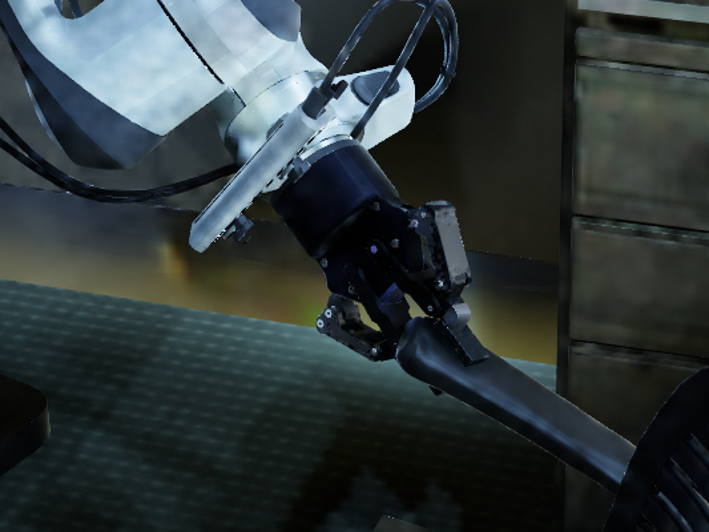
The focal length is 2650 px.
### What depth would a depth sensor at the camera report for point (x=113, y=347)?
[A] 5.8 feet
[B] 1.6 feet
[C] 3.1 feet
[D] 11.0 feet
D

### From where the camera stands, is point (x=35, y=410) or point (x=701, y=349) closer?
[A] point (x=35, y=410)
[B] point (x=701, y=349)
A

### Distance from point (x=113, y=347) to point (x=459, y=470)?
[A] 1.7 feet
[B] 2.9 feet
A

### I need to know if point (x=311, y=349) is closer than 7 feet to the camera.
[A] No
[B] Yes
A

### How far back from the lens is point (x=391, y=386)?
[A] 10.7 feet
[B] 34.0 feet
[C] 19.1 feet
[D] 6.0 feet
A

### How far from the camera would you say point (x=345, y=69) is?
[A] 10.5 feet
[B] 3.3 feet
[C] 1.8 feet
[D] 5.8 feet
A

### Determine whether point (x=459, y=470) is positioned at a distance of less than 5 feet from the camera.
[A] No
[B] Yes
A

